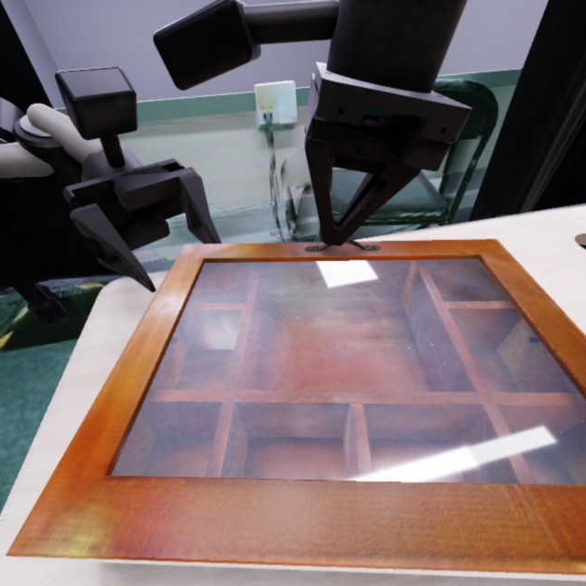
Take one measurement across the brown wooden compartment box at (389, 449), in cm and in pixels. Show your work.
Physical size ≈ 18.9 cm
Opposite edges: (385, 573), (398, 241)
Size in pixels = √((398 - 385)² + (573 - 241)²) = 332 px
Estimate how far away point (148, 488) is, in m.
0.108
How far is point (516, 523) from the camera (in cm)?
9.6
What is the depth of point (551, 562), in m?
0.089
